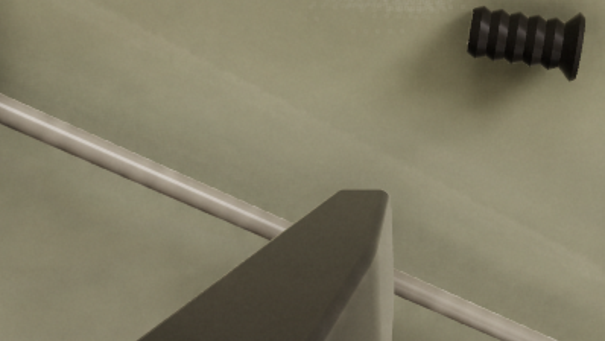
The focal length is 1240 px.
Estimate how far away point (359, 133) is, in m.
0.124
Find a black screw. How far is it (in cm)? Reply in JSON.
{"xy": [490, 25], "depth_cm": 10.9}
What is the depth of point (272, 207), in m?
0.132
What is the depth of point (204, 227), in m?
0.134
